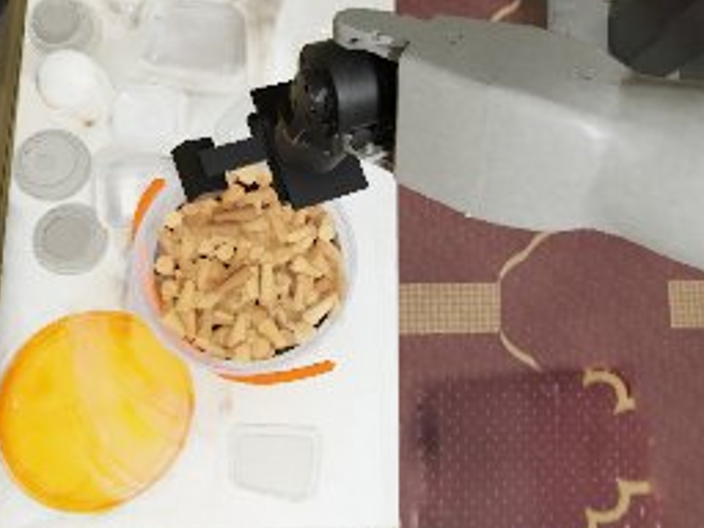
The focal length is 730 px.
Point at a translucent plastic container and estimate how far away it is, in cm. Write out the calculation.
Pixel: (160, 125)
Endpoints: (112, 118), (181, 118)
Span in the image = 181 - 112 = 69 px
Actual span ≈ 7.3 cm
Depth = focal length × actual span / span in the image = 730 × 7.3 / 69 = 77.2 cm
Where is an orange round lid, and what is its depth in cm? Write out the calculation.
Pixel: (86, 394)
Endpoints: (20, 343), (159, 482)
Span in the image = √((159 - 20)² + (482 - 343)²) = 197 px
Actual span ≈ 21.1 cm
Depth = focal length × actual span / span in the image = 730 × 21.1 / 197 = 78.2 cm
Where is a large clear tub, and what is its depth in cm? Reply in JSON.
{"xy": [152, 301], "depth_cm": 68.1}
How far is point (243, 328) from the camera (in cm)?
68.4
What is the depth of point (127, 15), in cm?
82.6
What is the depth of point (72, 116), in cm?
79.3
